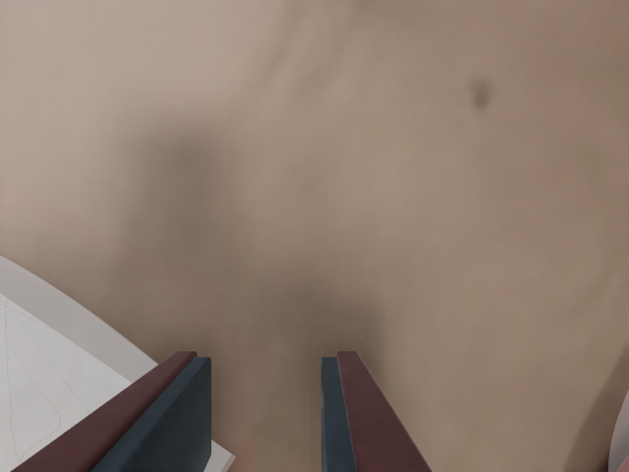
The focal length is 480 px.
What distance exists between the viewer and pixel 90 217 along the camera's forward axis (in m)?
0.125

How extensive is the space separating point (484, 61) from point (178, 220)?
0.088 metres

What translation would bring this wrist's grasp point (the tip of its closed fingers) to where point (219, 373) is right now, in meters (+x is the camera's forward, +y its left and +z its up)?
(0.031, 0.015, -0.002)

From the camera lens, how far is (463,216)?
123 mm

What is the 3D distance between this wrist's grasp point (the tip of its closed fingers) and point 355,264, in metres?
0.045

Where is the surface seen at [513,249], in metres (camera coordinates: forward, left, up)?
(0.123, -0.051, -0.003)

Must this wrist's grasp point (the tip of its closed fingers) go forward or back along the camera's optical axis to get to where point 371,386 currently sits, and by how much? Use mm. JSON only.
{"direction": "back", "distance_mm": 19}

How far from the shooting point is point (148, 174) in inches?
4.90

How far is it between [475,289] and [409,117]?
0.154 feet

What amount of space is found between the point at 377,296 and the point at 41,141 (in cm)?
9.6

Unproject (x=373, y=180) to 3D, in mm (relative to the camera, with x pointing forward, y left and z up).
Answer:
(123, -15, 14)

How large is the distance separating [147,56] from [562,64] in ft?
0.350

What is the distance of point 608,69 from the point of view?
4.84 inches

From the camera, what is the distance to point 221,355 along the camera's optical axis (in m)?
0.123

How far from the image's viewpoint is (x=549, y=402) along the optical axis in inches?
4.79

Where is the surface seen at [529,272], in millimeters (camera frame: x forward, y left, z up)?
(122, -54, -9)

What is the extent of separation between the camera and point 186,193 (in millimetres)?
124

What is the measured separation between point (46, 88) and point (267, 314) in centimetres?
8.2

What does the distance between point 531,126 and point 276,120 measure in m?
0.065

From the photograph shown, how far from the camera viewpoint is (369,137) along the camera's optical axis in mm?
124

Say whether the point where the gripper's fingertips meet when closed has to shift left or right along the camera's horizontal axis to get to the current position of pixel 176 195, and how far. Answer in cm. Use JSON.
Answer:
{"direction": "left", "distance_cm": 2.6}

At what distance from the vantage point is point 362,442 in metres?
0.054
